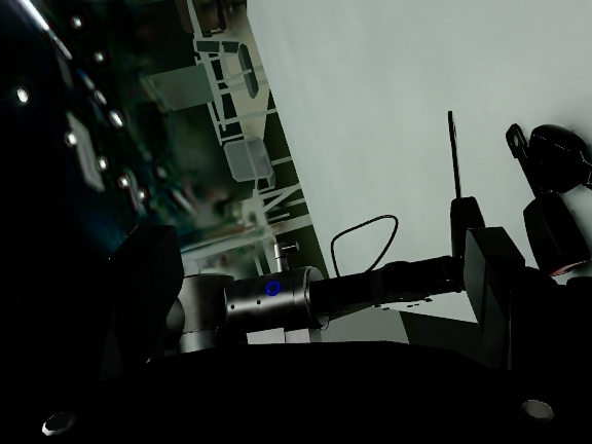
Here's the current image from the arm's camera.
> How should I move, left or right, to get my gripper in line with the black buckle at (558, 158)?
[A] right [B] left
A
> You're looking through the wrist camera. How would you move to aim straight at the point at (539, 39)?
[A] left: 180 millimeters; up: 10 millimeters [B] right: 180 millimeters; up: 10 millimeters
B
> Along the approach axis only, how far from the fingertips to the point at (539, 39)?
[A] 1082 millimeters [B] 387 millimeters [C] 647 millimeters
B
> Sideways adjustment for the black seat belt buckle at (469, 210)?
[A] right: 108 millimeters [B] left: 108 millimeters
A
